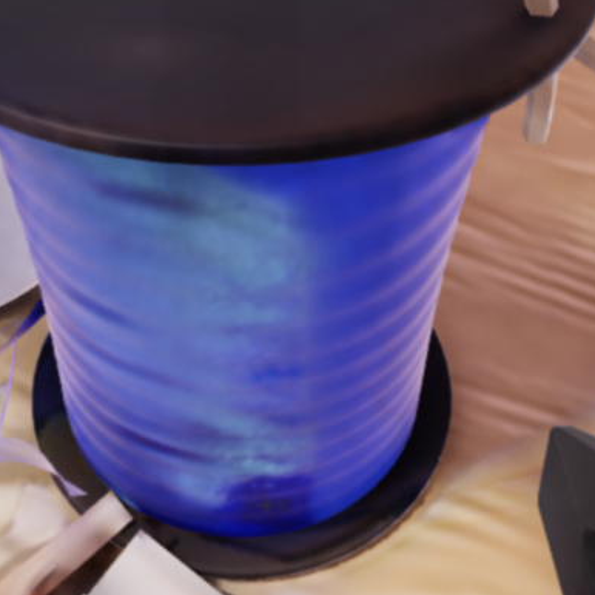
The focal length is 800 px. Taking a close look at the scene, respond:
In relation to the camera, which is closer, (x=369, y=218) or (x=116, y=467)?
(x=369, y=218)

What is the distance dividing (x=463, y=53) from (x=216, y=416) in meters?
0.07

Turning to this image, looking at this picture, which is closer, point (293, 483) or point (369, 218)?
point (369, 218)

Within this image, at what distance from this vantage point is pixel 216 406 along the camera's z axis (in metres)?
0.12

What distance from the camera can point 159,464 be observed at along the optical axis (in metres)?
0.13

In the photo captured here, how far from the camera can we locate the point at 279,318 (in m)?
0.10

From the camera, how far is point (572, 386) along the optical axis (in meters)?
0.18

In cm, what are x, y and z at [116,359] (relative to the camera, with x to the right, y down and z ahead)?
(-2.7, 0.9, 11.6)

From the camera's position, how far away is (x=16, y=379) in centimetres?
17.1

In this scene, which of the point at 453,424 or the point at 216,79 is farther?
the point at 453,424

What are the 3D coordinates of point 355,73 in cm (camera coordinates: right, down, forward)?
(0.6, -2.2, 7.7)

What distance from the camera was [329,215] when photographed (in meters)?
0.09

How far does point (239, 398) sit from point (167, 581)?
3.9 centimetres

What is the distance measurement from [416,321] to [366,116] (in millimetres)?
58

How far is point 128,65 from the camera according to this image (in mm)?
77

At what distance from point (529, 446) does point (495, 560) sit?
1.02 inches

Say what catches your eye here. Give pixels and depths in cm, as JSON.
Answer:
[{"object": "loose ribbon scraps", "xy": [8, 449], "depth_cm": 15.3}]

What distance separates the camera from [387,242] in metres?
0.10
